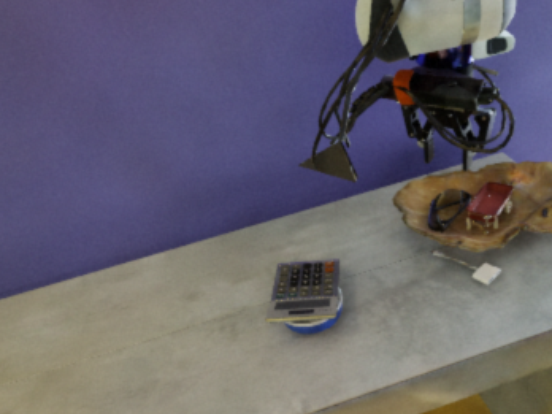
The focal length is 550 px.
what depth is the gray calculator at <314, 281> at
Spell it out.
eighty-four centimetres
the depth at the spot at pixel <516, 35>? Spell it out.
one hundred four centimetres
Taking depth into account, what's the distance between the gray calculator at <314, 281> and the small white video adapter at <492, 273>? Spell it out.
twenty-seven centimetres
